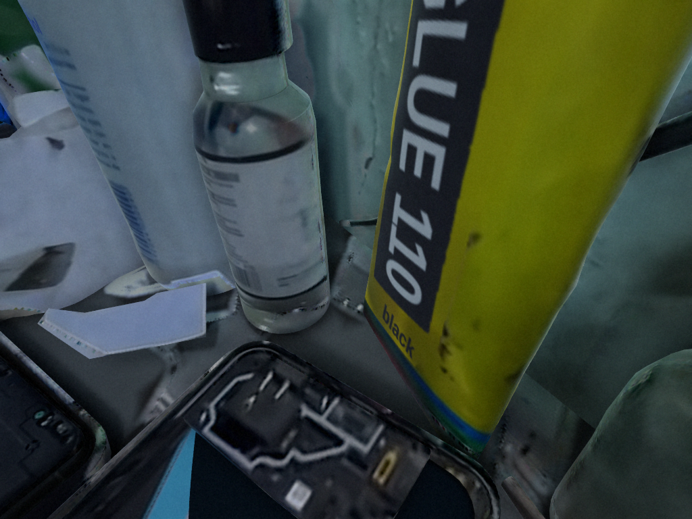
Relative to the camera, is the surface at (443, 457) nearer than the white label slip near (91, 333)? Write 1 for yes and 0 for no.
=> 1
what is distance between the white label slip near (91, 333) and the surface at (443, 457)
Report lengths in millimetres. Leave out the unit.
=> 117
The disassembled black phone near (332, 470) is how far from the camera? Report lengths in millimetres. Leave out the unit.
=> 99
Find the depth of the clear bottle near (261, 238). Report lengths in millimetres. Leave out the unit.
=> 124
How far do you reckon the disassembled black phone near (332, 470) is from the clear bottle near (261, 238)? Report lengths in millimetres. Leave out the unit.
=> 63
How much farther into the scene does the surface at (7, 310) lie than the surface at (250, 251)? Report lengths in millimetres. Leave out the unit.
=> 34
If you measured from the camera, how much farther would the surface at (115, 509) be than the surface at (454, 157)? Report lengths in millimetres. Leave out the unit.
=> 27
